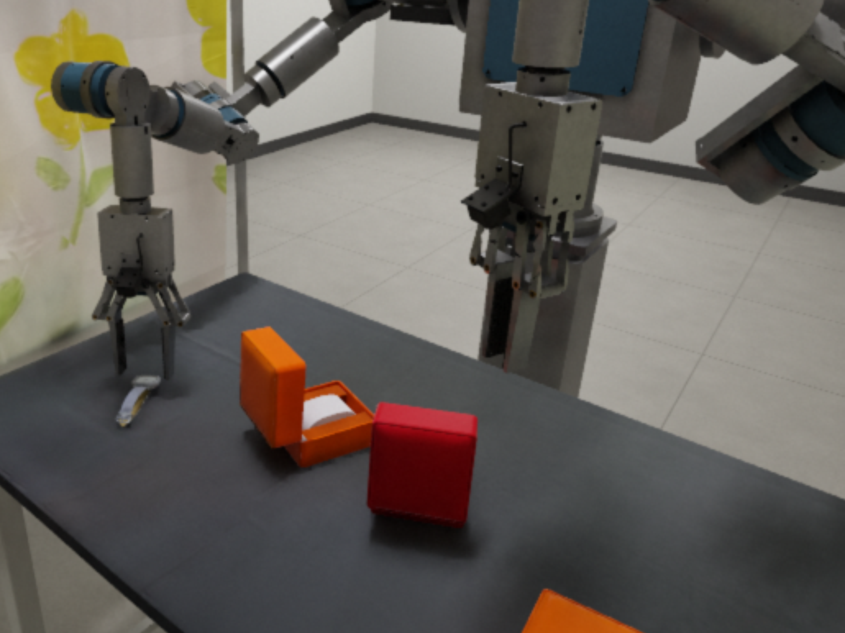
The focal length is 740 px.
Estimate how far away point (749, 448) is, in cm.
211.7
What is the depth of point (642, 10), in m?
0.880
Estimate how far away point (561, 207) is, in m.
0.541
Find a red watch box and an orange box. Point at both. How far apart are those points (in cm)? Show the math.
Red watch box: at (424, 474), depth ≈ 70.8 cm
Orange box: at (281, 422), depth ≈ 81.3 cm
Difference in the image plane ≈ 14.5 cm
Depth difference = 81.3 − 70.8 = 10.5 cm
Straight-line distance = √(difference in the image plane² + depth difference²) = √(14.5² + 10.5²) = 17.9 cm
